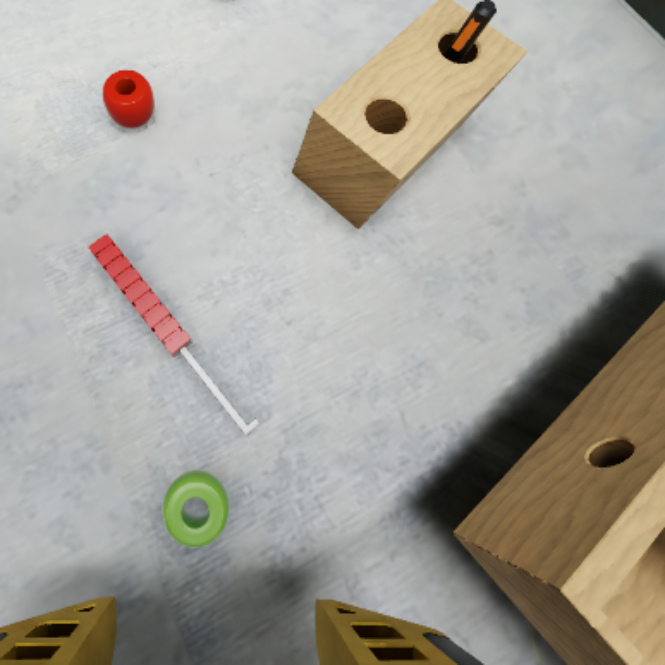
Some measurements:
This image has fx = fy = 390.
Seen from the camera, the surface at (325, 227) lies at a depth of 21.8 cm.
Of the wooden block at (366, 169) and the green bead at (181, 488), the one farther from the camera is the wooden block.
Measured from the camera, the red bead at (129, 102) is 17.2 cm away.
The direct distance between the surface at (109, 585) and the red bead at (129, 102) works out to 23.4 cm.
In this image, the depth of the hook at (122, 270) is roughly 16.5 cm.
